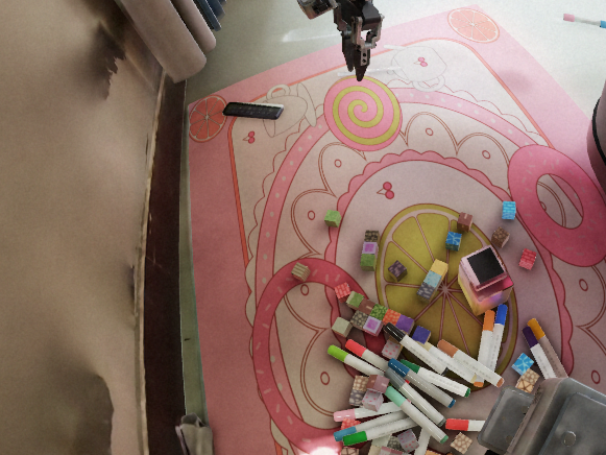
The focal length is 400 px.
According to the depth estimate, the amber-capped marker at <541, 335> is 0.46 m from the camera.
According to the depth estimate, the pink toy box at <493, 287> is 0.47 m from the camera.
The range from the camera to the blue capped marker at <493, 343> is 0.48 m.
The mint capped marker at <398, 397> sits 0.47 m from the camera.
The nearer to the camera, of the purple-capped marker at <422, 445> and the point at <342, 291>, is the purple-capped marker at <422, 445>.
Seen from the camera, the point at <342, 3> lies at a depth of 0.50 m.
